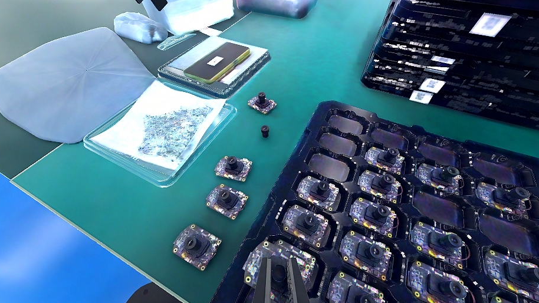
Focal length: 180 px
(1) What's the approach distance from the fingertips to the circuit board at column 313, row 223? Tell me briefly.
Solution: Looks like 0.061 metres.
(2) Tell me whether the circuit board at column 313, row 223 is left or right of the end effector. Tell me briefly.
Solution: My answer: right.
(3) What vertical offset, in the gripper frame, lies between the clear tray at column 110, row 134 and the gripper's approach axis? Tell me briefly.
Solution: Shift 0.124 metres up to line up.
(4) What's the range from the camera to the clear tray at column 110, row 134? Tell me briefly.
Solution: Looks like 0.315 metres.
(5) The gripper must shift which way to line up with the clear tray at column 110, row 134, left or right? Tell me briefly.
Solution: Left, I think.
